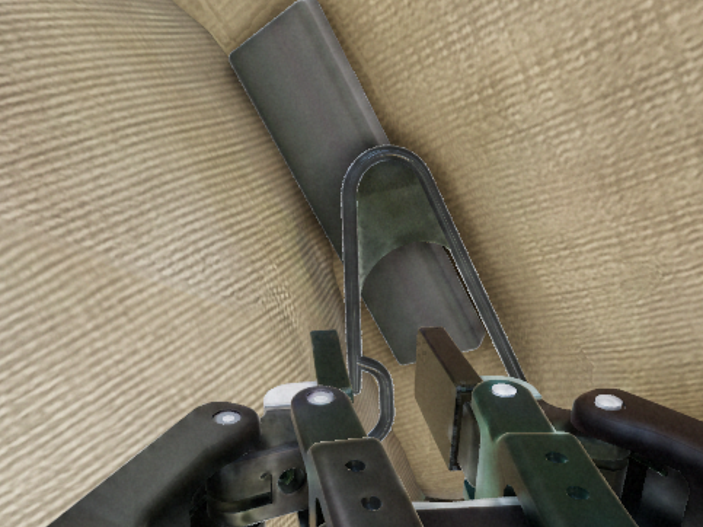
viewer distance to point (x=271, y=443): 0.115 meters
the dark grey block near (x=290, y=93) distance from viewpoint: 0.303 meters
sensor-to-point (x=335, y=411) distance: 0.116 meters
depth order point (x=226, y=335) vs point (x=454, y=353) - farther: point (x=226, y=335)
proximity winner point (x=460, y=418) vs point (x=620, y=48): point (x=460, y=418)
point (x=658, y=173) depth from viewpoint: 0.250 meters
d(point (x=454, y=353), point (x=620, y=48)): 0.150 meters
